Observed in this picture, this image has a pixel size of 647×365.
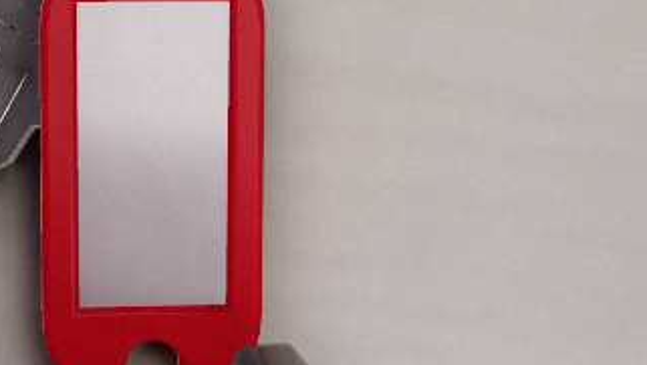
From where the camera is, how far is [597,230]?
0.545ft

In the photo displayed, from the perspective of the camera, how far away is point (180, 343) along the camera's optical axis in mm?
157

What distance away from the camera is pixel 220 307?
0.517 ft

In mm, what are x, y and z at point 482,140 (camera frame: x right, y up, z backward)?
(16, 4, -165)

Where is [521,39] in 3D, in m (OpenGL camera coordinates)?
(0.020, 0.014, -0.165)

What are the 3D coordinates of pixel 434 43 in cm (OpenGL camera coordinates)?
(1.1, 1.4, -16.4)

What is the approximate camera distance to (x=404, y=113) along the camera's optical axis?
0.538 ft

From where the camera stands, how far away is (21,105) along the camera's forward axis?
0.156 meters

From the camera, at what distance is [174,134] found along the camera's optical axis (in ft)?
0.507

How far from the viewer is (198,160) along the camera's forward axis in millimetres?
155

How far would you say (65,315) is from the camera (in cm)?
15.4

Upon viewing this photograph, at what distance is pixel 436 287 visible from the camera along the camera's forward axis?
16.4 cm
